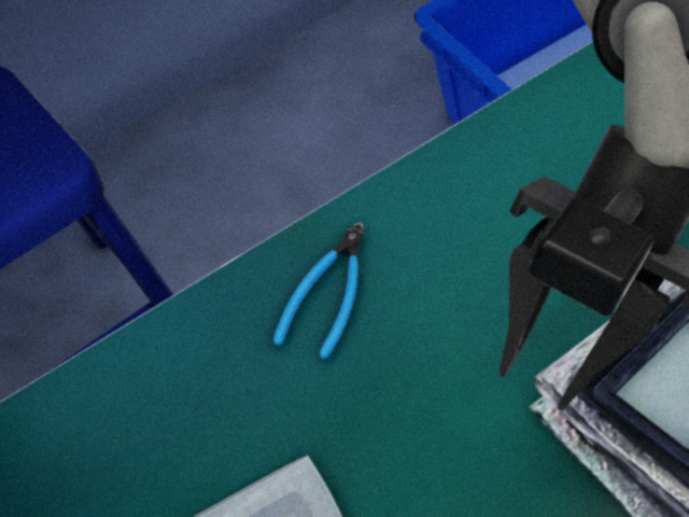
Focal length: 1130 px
Please tell me whether the spot at x=604, y=30 or the spot at x=429, y=152 is farther from the camera.
Answer:
the spot at x=429, y=152
what depth is the blue handled cutters located at x=355, y=236 at
Answer:
approximately 86.0 cm
I want the depth gap: how far behind the spot at x=459, y=163 is the spot at x=376, y=75?
Answer:
approximately 113.1 cm
Quick one: the spot at x=365, y=271 nearer the lens than the spot at x=637, y=134?
Answer:
nope
